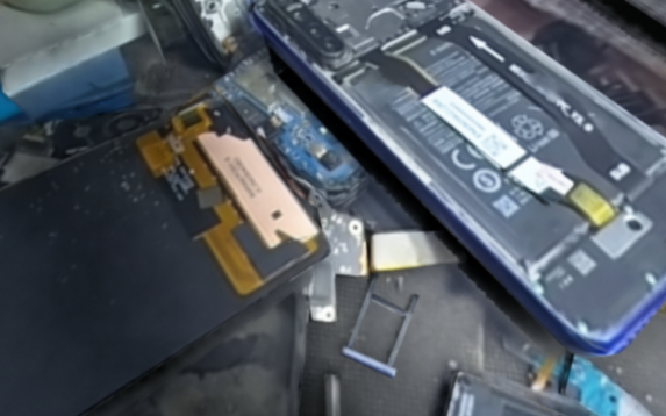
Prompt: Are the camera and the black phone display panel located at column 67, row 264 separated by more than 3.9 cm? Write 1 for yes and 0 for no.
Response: 1

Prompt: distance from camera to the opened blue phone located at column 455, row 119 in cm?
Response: 11.2 cm.

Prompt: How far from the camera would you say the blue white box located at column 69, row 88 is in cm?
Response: 13.7 cm.

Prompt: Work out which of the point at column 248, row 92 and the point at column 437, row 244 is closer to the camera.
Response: The point at column 437, row 244.

